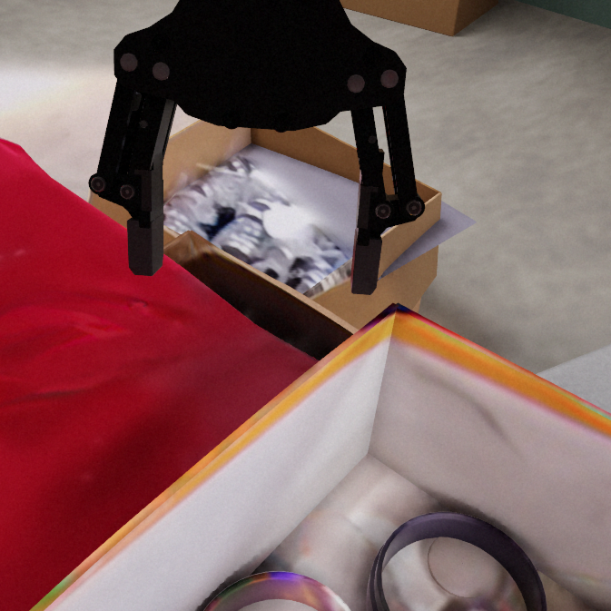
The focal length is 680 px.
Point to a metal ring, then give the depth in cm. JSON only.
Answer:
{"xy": [332, 603], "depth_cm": 28.0}

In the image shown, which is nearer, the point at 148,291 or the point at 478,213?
the point at 148,291

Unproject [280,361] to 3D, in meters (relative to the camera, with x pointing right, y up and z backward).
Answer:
(-0.015, -0.033, -0.405)

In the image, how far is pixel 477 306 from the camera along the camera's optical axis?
1.479 meters

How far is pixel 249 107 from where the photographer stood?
0.210 m

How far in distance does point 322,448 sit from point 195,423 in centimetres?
9.8

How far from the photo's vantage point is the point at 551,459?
272mm

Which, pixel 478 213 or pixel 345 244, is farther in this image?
pixel 478 213

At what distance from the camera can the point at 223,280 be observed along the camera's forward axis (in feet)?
2.547

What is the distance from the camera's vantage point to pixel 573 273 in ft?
5.147

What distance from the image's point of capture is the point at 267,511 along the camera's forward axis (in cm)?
28.5

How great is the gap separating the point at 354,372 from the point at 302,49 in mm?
133

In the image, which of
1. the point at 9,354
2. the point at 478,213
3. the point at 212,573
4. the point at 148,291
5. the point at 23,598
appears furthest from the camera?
the point at 478,213

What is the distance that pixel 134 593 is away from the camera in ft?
0.740

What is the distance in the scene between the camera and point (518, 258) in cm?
160.4

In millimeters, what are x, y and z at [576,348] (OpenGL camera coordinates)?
(551, -87, -1396)

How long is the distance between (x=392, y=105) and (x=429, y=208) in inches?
40.41

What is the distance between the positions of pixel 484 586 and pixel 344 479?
8.0cm
